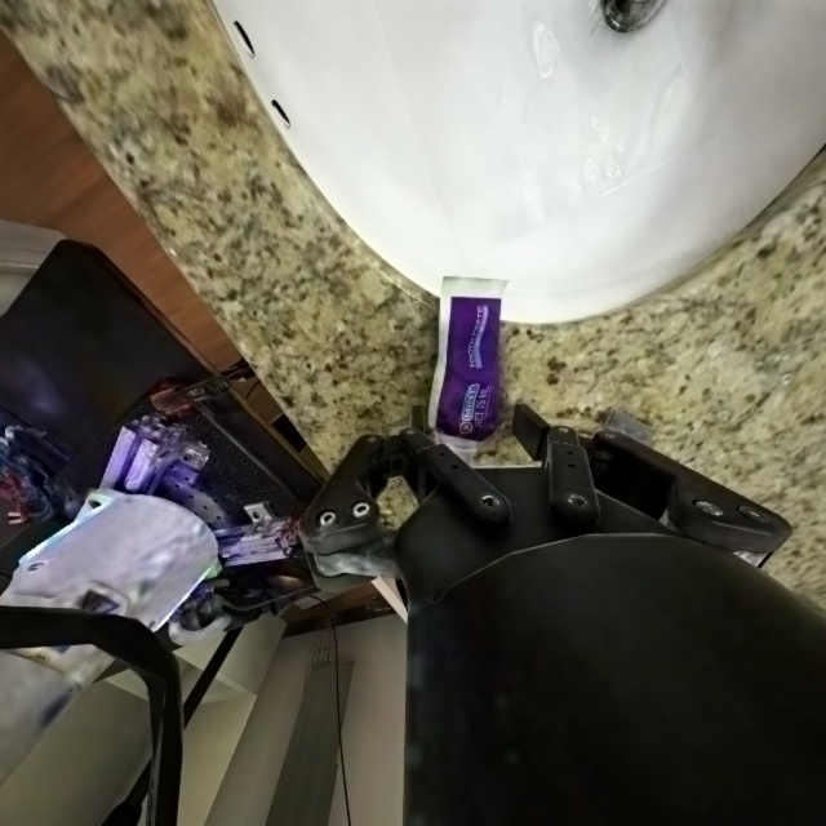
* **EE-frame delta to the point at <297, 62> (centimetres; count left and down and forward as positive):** [11.9, -22.4, 9.4]
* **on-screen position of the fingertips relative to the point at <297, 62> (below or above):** below
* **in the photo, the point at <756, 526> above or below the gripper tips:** below
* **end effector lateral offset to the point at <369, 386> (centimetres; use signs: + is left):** 7.1
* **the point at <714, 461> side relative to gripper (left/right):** right
